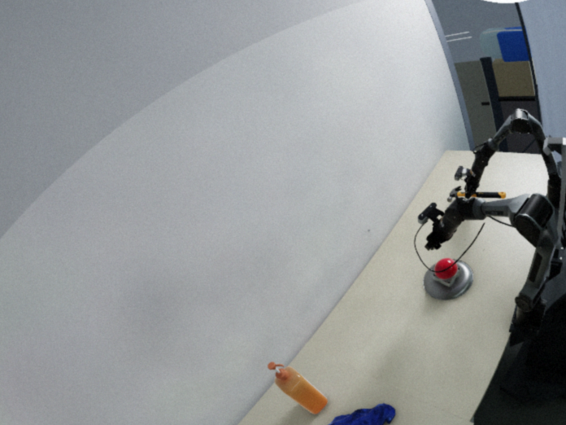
which is deeper the soap bottle at column 298, row 383 or the silver metal plate at column 431, row 284 Answer: The silver metal plate
What's the distance to point column 313, row 176 from the camera position? Answer: Approximately 109.5 cm
I'd like the distance from the camera to the blue cloth at column 370, row 421. Answer: Approximately 72.9 cm
Checking: how far is point column 408, row 54 from my camera right now? Answer: Approximately 141.5 cm
Which has more distance from the camera: point column 45, row 216 or point column 378, row 166? Answer: Point column 378, row 166
Along the viewing direction, how far away is point column 173, row 319? Answer: Approximately 82.4 cm
Determine the distance from the blue cloth at column 370, row 421 to the soap bottle at column 298, row 383. Answer: Approximately 24.3 cm
Pick the nearer of point column 293, row 151 and point column 84, row 309. Answer: Point column 84, row 309
